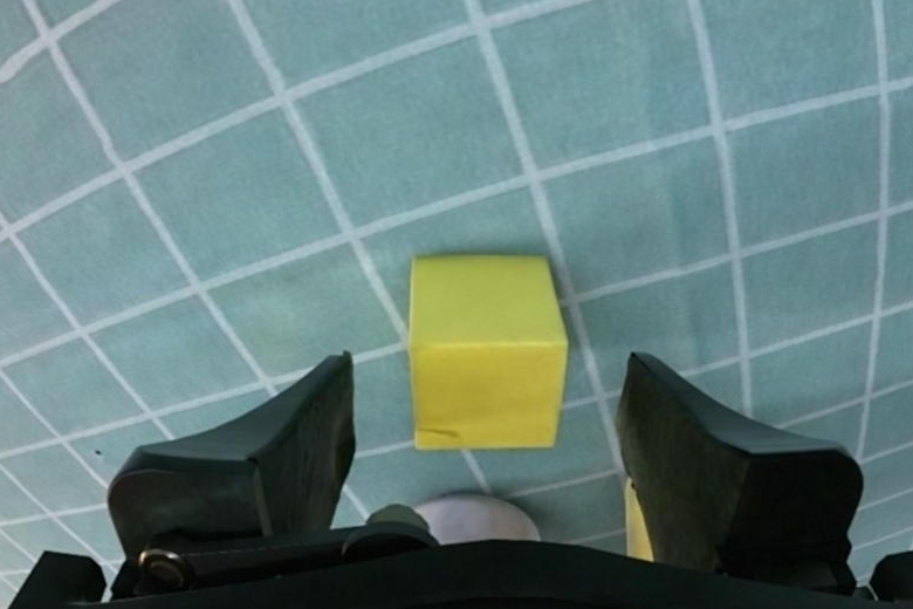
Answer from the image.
(1) Tell me if the yellow block would slide into a 5 centimeters opening without touching the sides.
Solution: Yes.
(2) What is the distance between the camera and the yellow block? Roughly is fine.
Solution: 15 centimeters.
